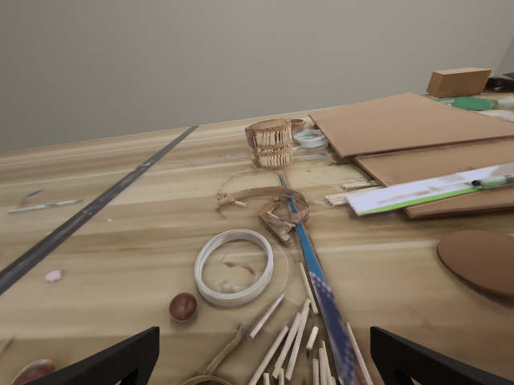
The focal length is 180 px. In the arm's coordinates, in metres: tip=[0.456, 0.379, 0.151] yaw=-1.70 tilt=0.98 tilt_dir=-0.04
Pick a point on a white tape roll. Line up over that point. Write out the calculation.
White tape roll: at (210, 295)
Where the gripper would land: (276, 381)
Gap right in the image ≈ -0.060 m
Gap up in the image ≈ 0.058 m
Image right, in the arm's axes = (cos(yaw), sin(yaw)) = (cos(-1.70), sin(-1.70)) = (-0.129, -0.992)
Image up, in the arm's axes = (-sin(yaw), cos(yaw)) = (0.992, -0.129)
Move = gap right * image right + gap up * image up = -0.060 * (-0.129, -0.992) + 0.058 * (0.992, -0.129) = (0.065, 0.052) m
Target = tip + move = (0.456, 0.379) + (0.065, 0.052) = (0.521, 0.431) m
Length of the move = sqrt(0.065^2 + 0.052^2) = 0.083 m
Lined up before the move (within 0.02 m)? 0.083 >= 0.02, so no
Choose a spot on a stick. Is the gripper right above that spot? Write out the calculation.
Stick: at (279, 337)
Where the gripper would land: (276, 381)
Gap right in the image ≈ 0.006 m
Gap up in the image ≈ 0.023 m
Image right, in the arm's axes = (cos(yaw), sin(yaw)) = (cos(-1.70), sin(-1.70)) = (-0.129, -0.992)
Image up, in the arm's axes = (-sin(yaw), cos(yaw)) = (0.992, -0.129)
Move = gap right * image right + gap up * image up = 0.006 * (-0.129, -0.992) + 0.023 * (0.992, -0.129) = (0.022, -0.009) m
Target = tip + move = (0.456, 0.379) + (0.022, -0.009) = (0.478, 0.370) m
Length of the move = sqrt(0.022^2 + (-0.009)^2) = 0.024 m
Lined up (within 0.02 m)? 0.024 >= 0.02, so no
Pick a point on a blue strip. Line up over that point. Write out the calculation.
Blue strip: at (354, 375)
Where the gripper would land: (276, 381)
Gap right in the image ≈ 0.055 m
Gap up in the image ≈ 0.001 m
Image right, in the arm's axes = (cos(yaw), sin(yaw)) = (cos(-1.70), sin(-1.70)) = (-0.129, -0.992)
Image up, in the arm's axes = (-sin(yaw), cos(yaw)) = (0.992, -0.129)
Move = gap right * image right + gap up * image up = 0.055 * (-0.129, -0.992) + 0.001 * (0.992, -0.129) = (-0.006, -0.055) m
Target = tip + move = (0.456, 0.379) + (-0.006, -0.055) = (0.450, 0.324) m
Length of the move = sqrt((-0.006)^2 + (-0.055)^2) = 0.055 m
Lined up before the move (within 0.02 m)? 0.055 >= 0.02, so no
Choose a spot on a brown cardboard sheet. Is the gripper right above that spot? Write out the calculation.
Brown cardboard sheet: at (389, 164)
Where the gripper would land: (276, 381)
Gap right in the image ≈ 0.232 m
Gap up in the image ≈ 0.264 m
Image right, in the arm's axes = (cos(yaw), sin(yaw)) = (cos(-1.70), sin(-1.70)) = (-0.129, -0.992)
Image up, in the arm's axes = (-sin(yaw), cos(yaw)) = (0.992, -0.129)
Move = gap right * image right + gap up * image up = 0.232 * (-0.129, -0.992) + 0.264 * (0.992, -0.129) = (0.232, -0.264) m
Target = tip + move = (0.456, 0.379) + (0.232, -0.264) = (0.688, 0.115) m
Length of the move = sqrt(0.232^2 + (-0.264)^2) = 0.351 m
Lined up (within 0.02 m)? 0.351 >= 0.02, so no
